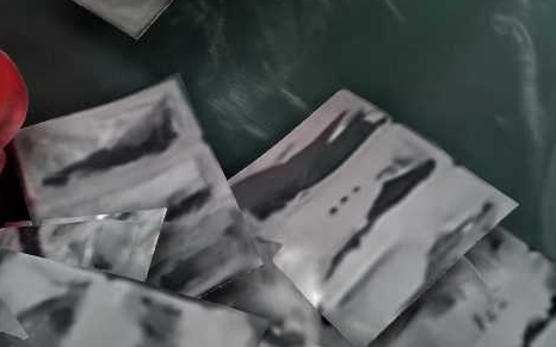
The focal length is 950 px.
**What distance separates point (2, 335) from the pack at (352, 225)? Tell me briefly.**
Around 10.9 cm, point to point.

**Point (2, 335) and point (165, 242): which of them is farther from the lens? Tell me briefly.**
The more distant is point (165, 242).

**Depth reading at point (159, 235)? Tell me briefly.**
30.3 cm, roughly.

